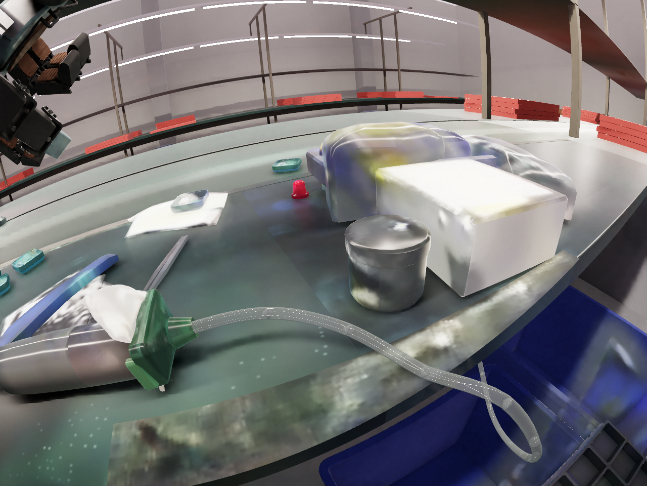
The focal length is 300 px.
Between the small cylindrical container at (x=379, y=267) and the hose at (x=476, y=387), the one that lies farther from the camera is the small cylindrical container.
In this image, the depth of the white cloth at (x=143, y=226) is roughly 10.8 in.
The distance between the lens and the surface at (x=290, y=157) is 19.7 in.
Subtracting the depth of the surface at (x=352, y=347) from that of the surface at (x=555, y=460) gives 9.5 in.
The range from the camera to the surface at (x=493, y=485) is 20.8 in.
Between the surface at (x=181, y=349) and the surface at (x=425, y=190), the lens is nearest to the surface at (x=181, y=349).
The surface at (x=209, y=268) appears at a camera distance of 7.7 in.
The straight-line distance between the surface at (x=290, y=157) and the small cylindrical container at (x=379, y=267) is 16.1 in.
